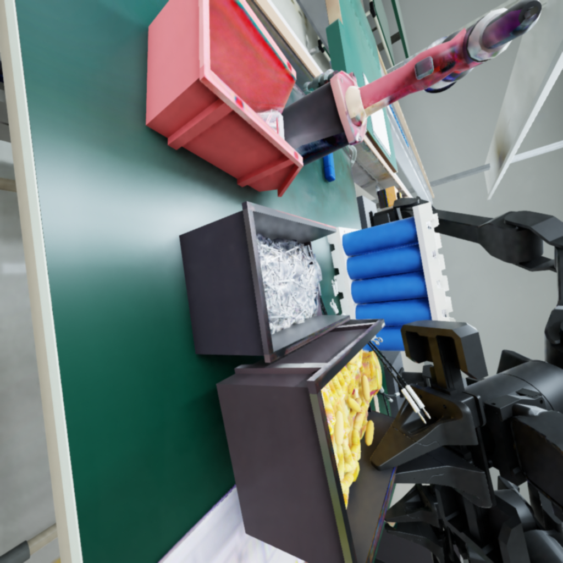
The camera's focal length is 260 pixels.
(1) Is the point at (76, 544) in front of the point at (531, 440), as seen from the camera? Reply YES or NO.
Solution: YES
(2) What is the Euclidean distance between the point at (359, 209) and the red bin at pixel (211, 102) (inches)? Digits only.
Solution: 23.0
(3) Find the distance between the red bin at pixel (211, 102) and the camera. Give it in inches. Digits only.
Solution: 7.2
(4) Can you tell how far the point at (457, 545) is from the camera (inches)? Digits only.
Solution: 15.0
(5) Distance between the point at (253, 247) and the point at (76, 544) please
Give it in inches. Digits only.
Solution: 7.3
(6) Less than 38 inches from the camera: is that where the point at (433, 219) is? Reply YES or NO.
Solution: YES
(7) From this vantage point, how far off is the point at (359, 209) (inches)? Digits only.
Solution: 27.7
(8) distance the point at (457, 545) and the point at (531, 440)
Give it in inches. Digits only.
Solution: 13.8
